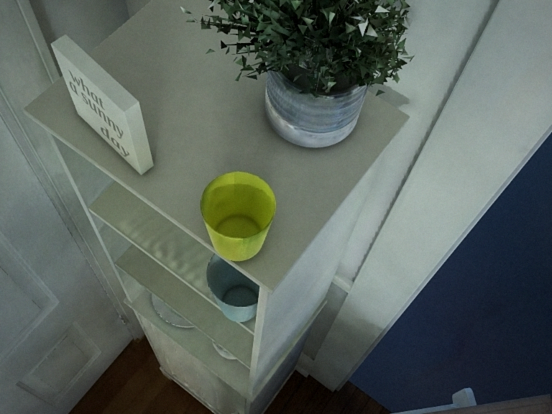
In this image, the depth of the small sign seen at (x=117, y=128) is roughly twenty-six inches.
The surface at (x=407, y=188) and the plant seen at (x=328, y=93) differ in depth, and the closer of them is the plant seen at (x=328, y=93).
Comparing how far the surface at (x=474, y=393) and the yellow green container seen at (x=242, y=200) are from the camera, the nearer is the yellow green container seen at (x=242, y=200).
The surface at (x=542, y=333) lies at roughly ninety-two inches from the camera.
